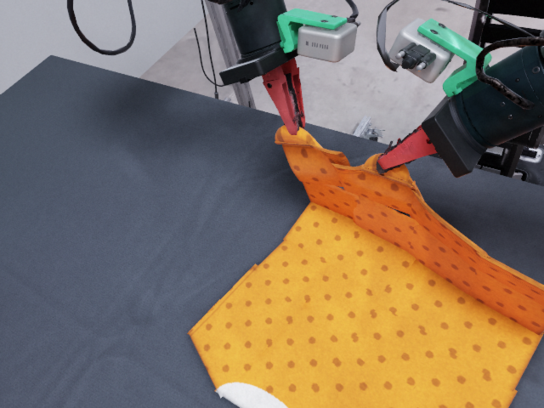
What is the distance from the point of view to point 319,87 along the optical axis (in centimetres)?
215.2

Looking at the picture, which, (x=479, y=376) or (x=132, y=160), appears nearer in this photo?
(x=479, y=376)

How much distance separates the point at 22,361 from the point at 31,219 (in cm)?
25.3

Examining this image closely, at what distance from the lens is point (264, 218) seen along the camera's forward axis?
612mm

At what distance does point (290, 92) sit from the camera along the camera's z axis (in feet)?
1.403

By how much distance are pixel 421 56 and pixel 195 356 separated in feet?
1.343

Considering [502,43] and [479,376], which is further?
[479,376]

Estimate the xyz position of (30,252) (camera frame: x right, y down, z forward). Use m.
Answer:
(-0.384, 0.076, 0.665)

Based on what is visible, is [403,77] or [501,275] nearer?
[501,275]

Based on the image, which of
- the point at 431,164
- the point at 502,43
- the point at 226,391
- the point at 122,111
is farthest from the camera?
the point at 122,111

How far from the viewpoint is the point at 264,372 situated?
1.556 ft

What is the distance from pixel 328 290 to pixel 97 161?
49.7 cm

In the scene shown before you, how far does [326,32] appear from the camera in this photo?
35.6cm

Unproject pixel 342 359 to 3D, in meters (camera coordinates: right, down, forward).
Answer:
(0.079, 0.173, 0.467)

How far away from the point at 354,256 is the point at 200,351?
0.223 metres

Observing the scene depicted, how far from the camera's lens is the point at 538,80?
0.277 m

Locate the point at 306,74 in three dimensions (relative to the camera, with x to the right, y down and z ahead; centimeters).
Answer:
(18.4, -69.3, 224.1)

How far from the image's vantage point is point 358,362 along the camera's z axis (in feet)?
1.516

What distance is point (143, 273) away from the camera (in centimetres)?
59.7

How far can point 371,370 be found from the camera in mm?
454

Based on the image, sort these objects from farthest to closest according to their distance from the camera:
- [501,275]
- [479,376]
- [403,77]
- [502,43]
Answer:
[403,77]
[479,376]
[501,275]
[502,43]

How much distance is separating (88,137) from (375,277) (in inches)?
23.99

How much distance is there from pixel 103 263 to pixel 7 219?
0.775 feet
